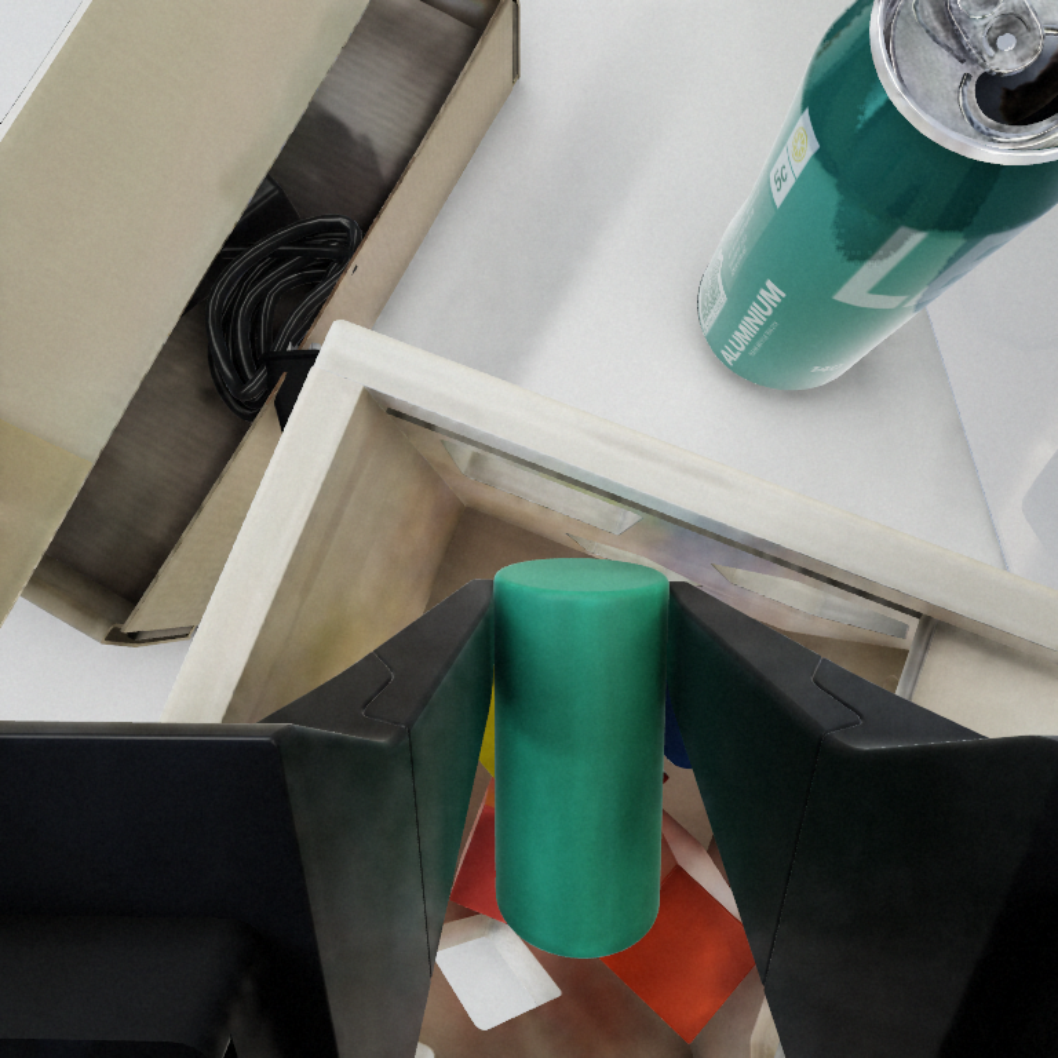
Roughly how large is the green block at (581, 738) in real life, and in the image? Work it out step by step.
Real span ≈ 6.4 cm
Edge pixels: (581, 558), (581, 958)
Span in the image = 958 − 558 = 400 px
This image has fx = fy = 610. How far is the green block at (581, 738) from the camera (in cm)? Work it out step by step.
Depth = focal length × real span ÷ span in the image = 610 × 6.4 ÷ 400 = 9.8 cm
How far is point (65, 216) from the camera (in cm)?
12.5
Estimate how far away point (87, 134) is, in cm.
12.4
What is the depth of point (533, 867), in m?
0.097
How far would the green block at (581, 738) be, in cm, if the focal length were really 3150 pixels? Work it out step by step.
Depth = focal length × real span ÷ span in the image = 3150 × 6.4 ÷ 400 = 50.4 cm
